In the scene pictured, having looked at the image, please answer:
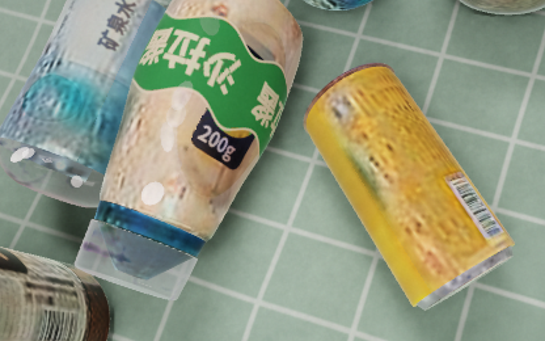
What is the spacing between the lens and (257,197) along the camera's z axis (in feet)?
0.83

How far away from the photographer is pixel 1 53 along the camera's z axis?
0.32 m

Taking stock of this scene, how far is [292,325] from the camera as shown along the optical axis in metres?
0.23

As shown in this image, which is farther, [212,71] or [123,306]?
[123,306]

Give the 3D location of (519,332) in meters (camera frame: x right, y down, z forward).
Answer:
(0.112, 0.073, 0.199)

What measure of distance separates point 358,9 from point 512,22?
85 mm

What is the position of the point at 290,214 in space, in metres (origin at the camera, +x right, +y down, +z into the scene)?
(0.010, 0.023, 0.246)

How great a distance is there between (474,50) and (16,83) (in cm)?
25.7

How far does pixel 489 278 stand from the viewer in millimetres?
211

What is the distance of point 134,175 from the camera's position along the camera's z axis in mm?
207

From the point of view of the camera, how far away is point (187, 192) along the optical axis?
8.32 inches

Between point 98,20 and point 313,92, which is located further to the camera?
point 313,92

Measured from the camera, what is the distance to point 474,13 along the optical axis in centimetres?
26.3

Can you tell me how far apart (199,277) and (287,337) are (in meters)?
0.05

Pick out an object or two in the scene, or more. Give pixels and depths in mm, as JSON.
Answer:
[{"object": "yellow can", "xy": [358, 143], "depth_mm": 200}, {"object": "beige sauce bottle", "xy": [191, 76], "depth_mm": 212}]

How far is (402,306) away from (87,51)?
0.18 meters

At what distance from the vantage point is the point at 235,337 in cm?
23.0

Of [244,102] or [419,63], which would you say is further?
[419,63]
